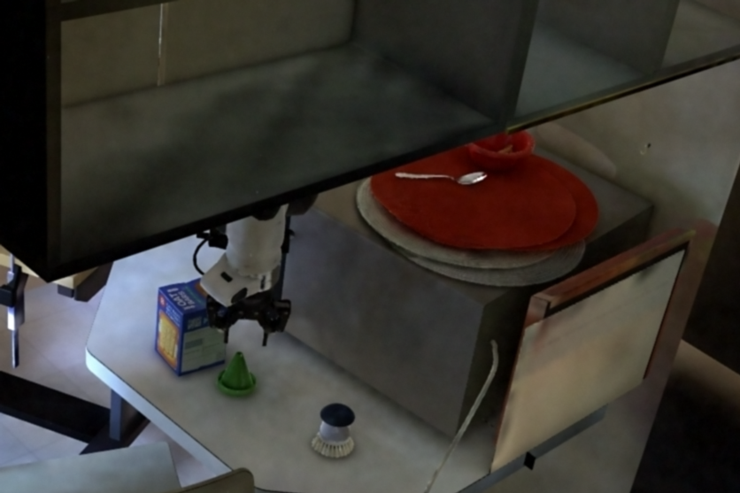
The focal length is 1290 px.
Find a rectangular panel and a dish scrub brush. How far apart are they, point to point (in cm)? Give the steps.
Rectangular panel: pixel (558, 360), depth ≈ 218.4 cm
Dish scrub brush: pixel (333, 419), depth ≈ 214.0 cm
Offset across the image ≈ 39.0 cm
Depth offset = 218.4 − 214.0 = 4.4 cm
Straight-line distance = √(offset across the image² + depth offset²) = √(39.0² + 4.4²) = 39.2 cm
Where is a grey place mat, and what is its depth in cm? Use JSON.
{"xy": [571, 259], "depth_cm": 223.1}
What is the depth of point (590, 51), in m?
1.980
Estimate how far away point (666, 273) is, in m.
2.327
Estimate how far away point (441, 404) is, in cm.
222.1
